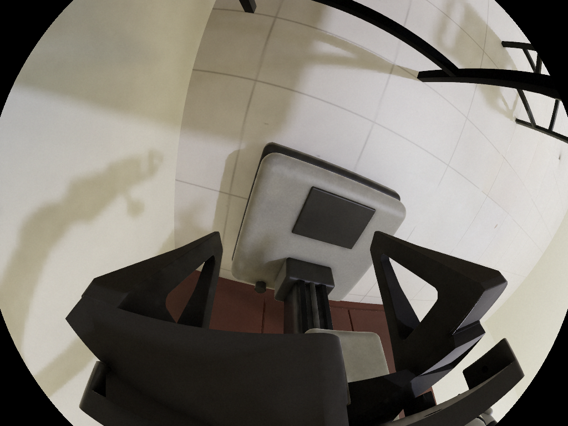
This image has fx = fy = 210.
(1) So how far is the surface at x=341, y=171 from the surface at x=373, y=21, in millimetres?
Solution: 426 mm.
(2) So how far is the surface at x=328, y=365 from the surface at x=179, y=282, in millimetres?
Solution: 60 mm.
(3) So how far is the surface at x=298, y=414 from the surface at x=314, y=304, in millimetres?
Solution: 527 mm.
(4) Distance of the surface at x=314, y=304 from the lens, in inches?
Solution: 19.6 in.
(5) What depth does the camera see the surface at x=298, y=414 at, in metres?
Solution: 0.021 m.
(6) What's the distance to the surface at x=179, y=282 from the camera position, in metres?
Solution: 0.066 m.
